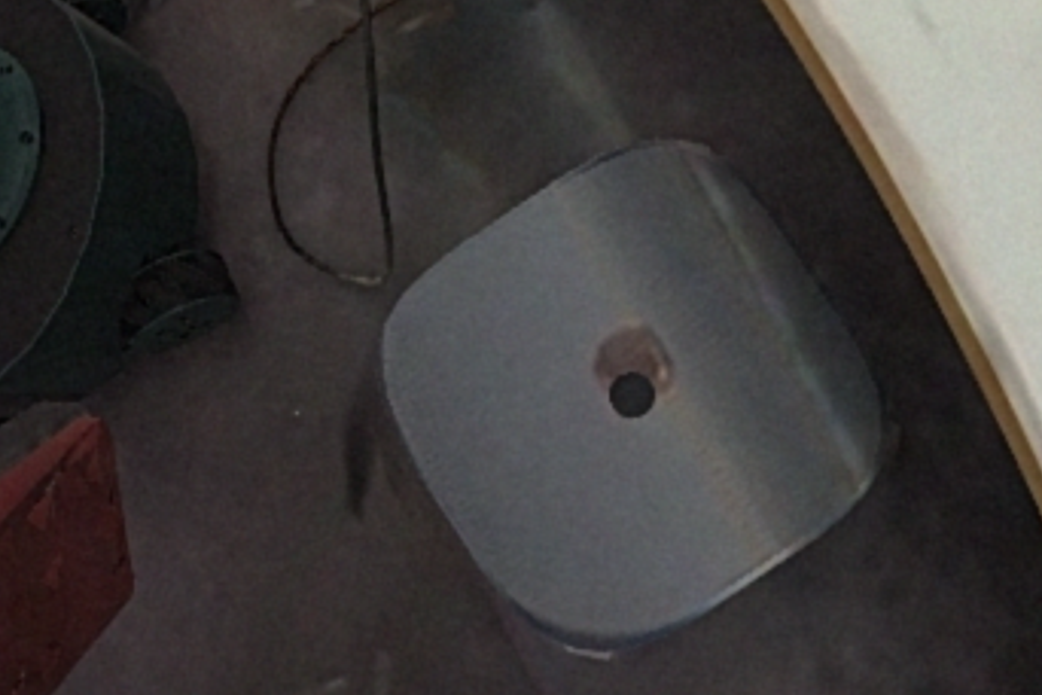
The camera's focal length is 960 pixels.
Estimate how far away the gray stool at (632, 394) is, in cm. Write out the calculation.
Real size ≈ 27.7 cm
Edges: (448, 518), (818, 271)
Size in pixels = √((818 - 448)² + (518 - 271)²) = 445 px
Distance = focal length · real size / size in pixels = 960 · 27.7 / 445 = 59.8 cm
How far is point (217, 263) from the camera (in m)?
0.97
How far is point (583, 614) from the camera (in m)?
0.59
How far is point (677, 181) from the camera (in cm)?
59.1
